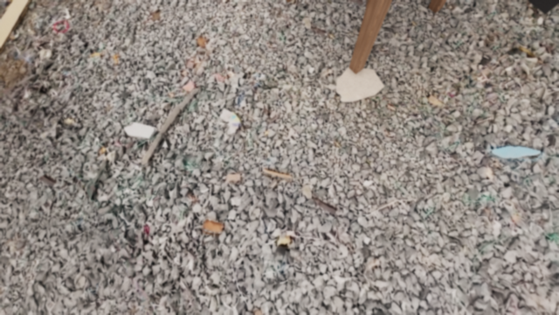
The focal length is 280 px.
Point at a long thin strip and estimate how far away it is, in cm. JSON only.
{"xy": [155, 143], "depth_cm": 88.5}
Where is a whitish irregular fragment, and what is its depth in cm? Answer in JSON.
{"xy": [226, 116], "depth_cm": 88.8}
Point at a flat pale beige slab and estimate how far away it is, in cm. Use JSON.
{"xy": [351, 93], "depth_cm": 88.7}
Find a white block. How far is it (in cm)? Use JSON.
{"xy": [148, 133], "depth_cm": 89.2}
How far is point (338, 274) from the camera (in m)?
0.777
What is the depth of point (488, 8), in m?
0.931
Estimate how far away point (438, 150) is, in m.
0.840
